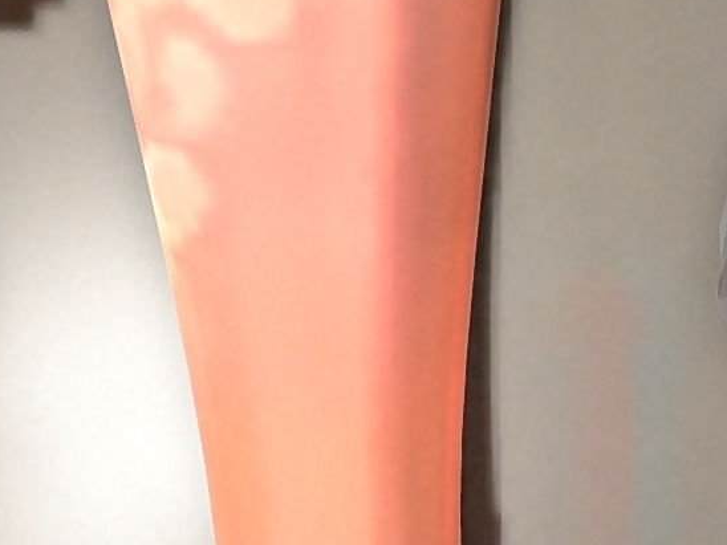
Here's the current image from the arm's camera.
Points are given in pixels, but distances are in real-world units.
- straight-line distance the spot at (316, 110) to the spot at (300, 360): 1.8 centimetres
- 3D dist the spot at (55, 386) to the spot at (596, 215): 5.0 centimetres
- the spot at (317, 463)–the spot at (252, 509) distance: 0.7 centimetres
- measured depth of the spot at (300, 360): 7.6 centimetres
- the spot at (596, 215) distance from lens: 9.3 centimetres
- the spot at (252, 509) depth from viewpoint: 8.3 centimetres
- excess range of the spot at (55, 386) relative to the spot at (316, 110): 3.5 centimetres
